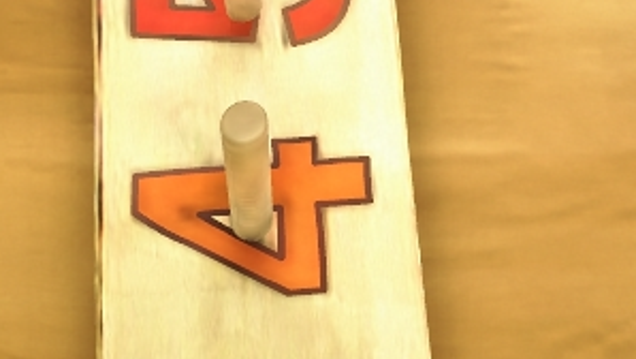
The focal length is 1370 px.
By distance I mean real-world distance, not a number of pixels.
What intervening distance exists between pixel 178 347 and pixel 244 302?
0.013 meters

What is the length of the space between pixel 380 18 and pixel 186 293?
0.200 ft

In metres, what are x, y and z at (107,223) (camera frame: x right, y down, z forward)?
(-0.036, 0.007, 0.234)

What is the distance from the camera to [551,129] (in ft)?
0.825

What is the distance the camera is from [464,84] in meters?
0.255

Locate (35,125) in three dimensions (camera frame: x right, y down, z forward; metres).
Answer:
(-0.052, -0.010, 0.254)

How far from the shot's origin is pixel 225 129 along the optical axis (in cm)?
19.6

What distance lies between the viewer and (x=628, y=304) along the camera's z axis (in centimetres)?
23.9

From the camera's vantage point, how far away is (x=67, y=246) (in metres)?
0.245

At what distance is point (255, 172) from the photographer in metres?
0.206

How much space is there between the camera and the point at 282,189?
0.235 metres

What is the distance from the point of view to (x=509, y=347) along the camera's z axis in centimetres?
23.7

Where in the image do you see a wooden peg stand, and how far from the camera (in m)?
[246, 161], 0.201 m
